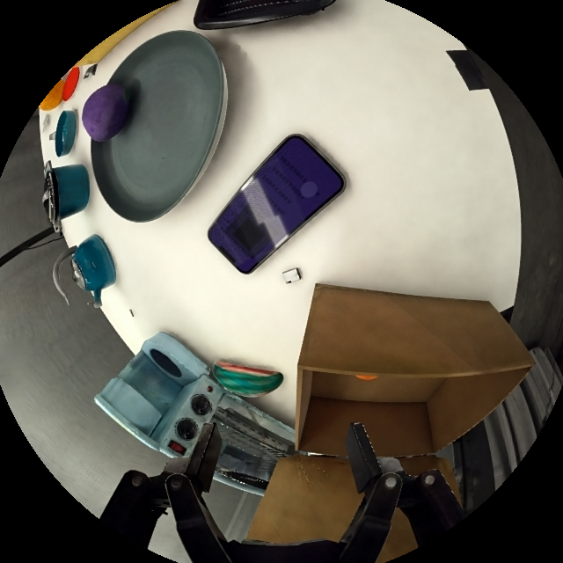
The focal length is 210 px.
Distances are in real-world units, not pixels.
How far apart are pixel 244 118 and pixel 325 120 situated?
79 mm

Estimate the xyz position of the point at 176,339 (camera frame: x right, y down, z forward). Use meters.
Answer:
(-0.207, 0.114, 0.360)

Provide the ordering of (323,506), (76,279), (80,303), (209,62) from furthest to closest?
1. (80,303)
2. (76,279)
3. (323,506)
4. (209,62)

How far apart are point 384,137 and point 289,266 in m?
0.165

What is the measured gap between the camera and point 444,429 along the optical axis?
0.186m

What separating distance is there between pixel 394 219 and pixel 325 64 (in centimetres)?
16.6

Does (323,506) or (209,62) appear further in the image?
(323,506)

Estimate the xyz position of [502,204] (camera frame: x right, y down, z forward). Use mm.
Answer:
(235, -82, 116)

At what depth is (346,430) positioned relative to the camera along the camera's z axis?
0.262m

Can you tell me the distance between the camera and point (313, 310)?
18.0 cm

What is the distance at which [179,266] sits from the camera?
272 mm

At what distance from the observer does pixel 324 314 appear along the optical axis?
0.575 ft

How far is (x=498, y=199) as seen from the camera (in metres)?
0.116

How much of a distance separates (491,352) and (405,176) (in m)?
0.177

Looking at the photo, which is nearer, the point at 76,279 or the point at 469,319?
the point at 469,319

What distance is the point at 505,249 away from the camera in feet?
0.441

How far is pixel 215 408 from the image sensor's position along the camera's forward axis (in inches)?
12.51
